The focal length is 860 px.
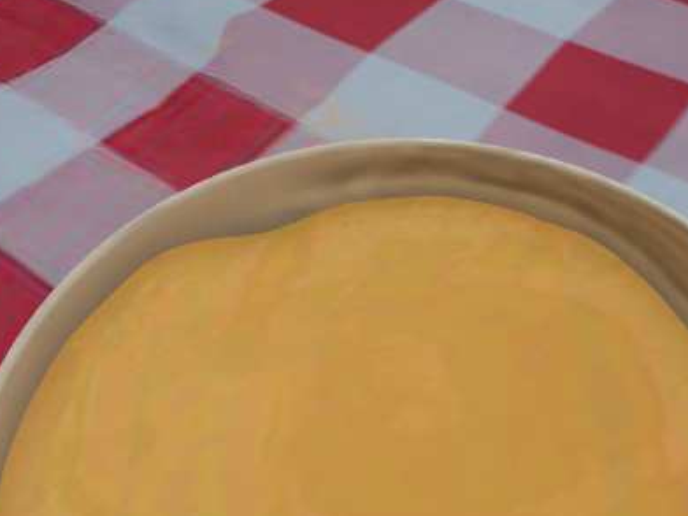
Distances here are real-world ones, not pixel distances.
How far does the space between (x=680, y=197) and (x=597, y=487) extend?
0.431 feet

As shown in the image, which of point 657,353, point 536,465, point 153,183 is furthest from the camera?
point 153,183

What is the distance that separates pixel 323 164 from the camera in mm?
151

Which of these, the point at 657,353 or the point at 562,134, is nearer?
the point at 657,353

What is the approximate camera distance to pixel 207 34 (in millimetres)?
275

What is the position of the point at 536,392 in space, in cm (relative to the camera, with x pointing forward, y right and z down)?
(12.5, 2.8, 2.0)

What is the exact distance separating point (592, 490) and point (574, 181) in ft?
0.180

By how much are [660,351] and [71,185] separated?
0.158 meters

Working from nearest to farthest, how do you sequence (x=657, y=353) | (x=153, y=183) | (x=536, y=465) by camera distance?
(x=536, y=465) → (x=657, y=353) → (x=153, y=183)

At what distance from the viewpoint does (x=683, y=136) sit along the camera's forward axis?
241 mm

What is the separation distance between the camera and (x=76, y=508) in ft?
0.369

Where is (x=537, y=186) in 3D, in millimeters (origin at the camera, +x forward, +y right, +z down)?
(150, 34, -12)

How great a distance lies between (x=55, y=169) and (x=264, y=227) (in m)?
0.103

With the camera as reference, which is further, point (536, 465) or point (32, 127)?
point (32, 127)

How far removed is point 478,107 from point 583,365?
0.437 feet

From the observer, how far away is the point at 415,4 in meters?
0.286

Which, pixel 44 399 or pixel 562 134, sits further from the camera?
pixel 562 134

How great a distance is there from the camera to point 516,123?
24.5 cm

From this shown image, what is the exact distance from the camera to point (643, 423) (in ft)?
0.408

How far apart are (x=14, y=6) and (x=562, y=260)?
0.221 meters

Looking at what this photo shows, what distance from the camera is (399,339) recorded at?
0.131m

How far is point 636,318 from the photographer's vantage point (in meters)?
0.140

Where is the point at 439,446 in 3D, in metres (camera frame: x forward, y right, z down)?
(0.117, 0.013, 0.026)
